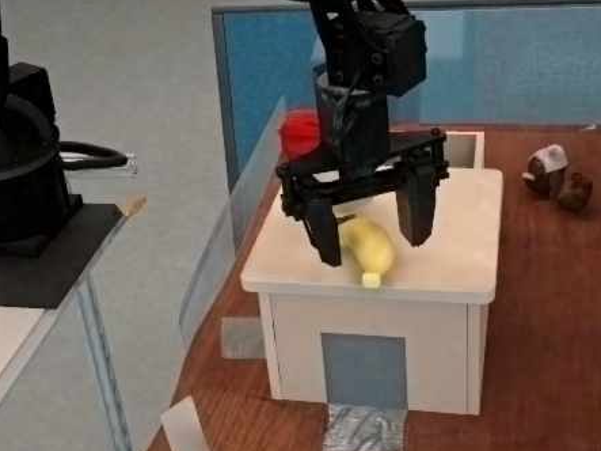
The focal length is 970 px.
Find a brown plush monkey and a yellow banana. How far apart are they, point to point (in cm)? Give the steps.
Brown plush monkey: pixel (555, 165), depth ≈ 81.8 cm
Yellow banana: pixel (373, 260), depth ≈ 55.4 cm
Difference in the image plane ≈ 19.4 cm
Depth difference = 81.8 - 55.4 = 26.4 cm
Straight-line distance = √(difference in the image plane² + depth difference²) = √(19.4² + 26.4²) = 32.8 cm
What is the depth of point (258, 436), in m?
0.61
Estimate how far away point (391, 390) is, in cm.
61.2
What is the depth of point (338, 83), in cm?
51.4
